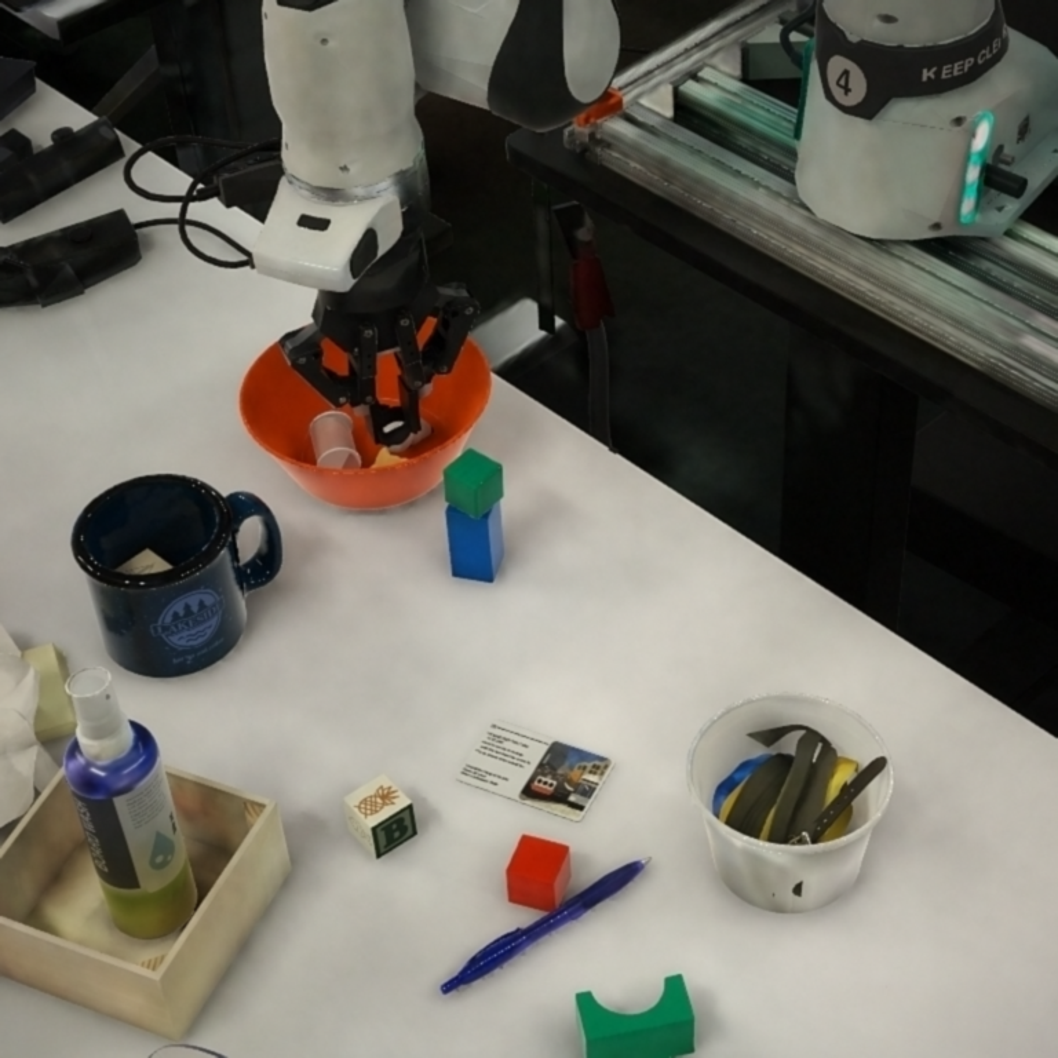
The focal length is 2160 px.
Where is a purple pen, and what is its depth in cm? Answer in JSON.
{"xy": [579, 903], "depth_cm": 124.3}
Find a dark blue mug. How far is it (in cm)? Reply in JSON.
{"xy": [115, 529], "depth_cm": 141.4}
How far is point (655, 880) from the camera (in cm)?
126.3
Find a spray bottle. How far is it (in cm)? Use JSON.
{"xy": [130, 857], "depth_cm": 119.6}
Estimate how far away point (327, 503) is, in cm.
152.0
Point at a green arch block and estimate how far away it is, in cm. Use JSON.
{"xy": [605, 1029], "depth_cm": 115.6}
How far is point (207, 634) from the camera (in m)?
1.389
